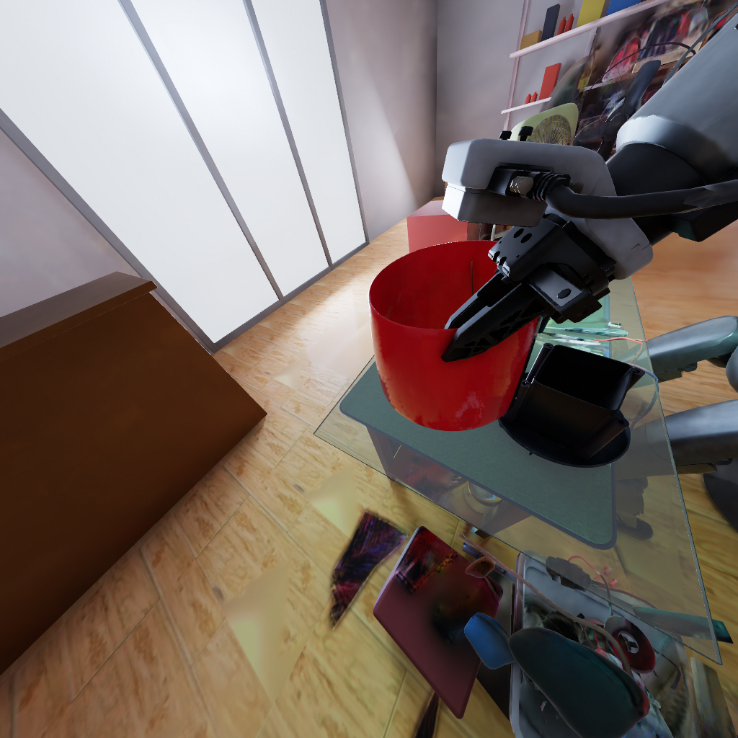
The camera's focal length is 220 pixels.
distant one of the spot at pixel 737,370, the spot at pixel 32,347 ... The spot at pixel 32,347
farther from camera (the spot at pixel 589,273 vs the spot at pixel 104,538) ... The spot at pixel 104,538
the spot at pixel 518,233 depth from viewpoint ... 13.3 cm
